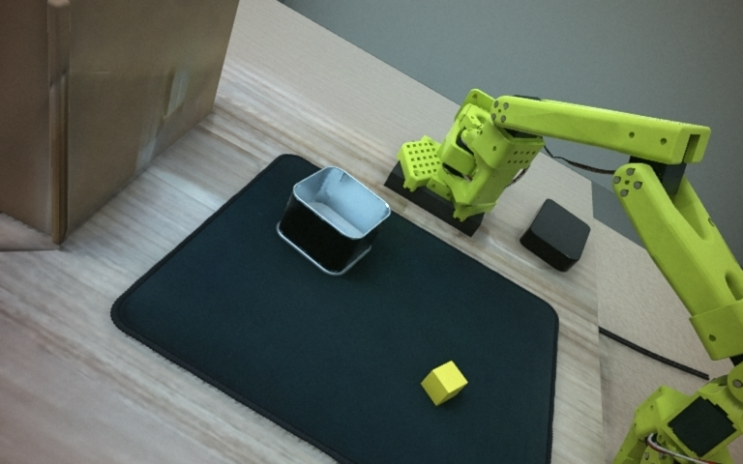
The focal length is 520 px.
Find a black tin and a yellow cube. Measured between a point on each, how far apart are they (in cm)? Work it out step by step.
Black tin: at (333, 242), depth ≈ 37.2 cm
Yellow cube: at (443, 388), depth ≈ 33.8 cm
Difference in the image plane ≈ 11.9 cm
Depth difference = 37.2 − 33.8 = 3.4 cm
Distance = √(difference in the image plane² + depth difference²) = √(11.9² + 3.4²) = 12.4 cm
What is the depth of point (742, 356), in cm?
31.1
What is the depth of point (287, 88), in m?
0.570
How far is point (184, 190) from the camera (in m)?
0.397
